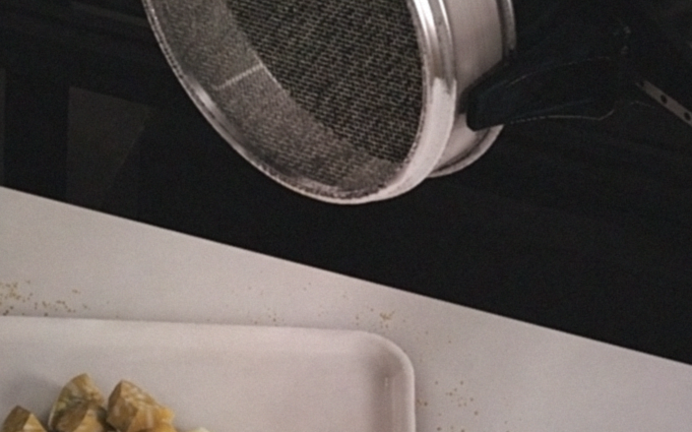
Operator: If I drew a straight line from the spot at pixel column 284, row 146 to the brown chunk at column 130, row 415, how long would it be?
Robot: 0.23 m
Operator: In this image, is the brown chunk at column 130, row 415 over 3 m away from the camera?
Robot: no
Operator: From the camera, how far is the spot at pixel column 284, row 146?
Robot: 2.27 m
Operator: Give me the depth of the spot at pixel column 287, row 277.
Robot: 2.56 m
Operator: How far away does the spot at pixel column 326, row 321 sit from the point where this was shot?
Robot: 2.54 m
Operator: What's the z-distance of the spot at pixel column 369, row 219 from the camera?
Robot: 2.95 m
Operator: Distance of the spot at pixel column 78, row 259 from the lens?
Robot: 2.56 m
